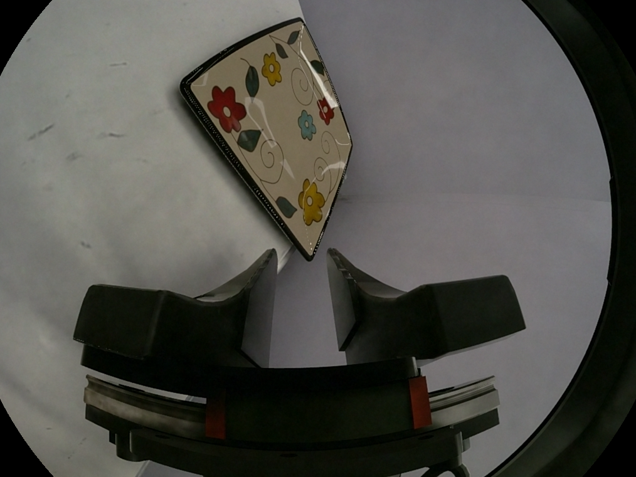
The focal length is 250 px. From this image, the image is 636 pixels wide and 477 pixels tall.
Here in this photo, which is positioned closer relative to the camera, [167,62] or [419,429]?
[419,429]

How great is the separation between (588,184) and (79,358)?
648mm

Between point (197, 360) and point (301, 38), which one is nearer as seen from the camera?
point (197, 360)

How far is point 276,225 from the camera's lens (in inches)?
9.36

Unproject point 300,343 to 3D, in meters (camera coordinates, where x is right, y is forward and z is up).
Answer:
(-0.019, 0.241, -0.110)

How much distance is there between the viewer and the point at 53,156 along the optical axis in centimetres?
6.4

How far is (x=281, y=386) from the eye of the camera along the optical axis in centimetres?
2.8

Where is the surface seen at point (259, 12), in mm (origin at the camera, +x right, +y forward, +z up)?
(-61, 174, 235)

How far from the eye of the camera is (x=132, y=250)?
0.112 meters

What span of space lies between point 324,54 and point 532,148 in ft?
1.208

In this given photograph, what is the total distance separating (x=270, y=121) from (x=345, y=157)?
0.532 ft

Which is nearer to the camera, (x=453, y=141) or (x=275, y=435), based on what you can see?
(x=275, y=435)

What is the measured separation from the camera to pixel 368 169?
1.413 ft

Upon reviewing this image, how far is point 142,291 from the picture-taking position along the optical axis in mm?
33

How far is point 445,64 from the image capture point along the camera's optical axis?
0.259m

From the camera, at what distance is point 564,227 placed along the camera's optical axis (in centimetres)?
23.6

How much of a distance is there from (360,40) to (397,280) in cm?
34.8
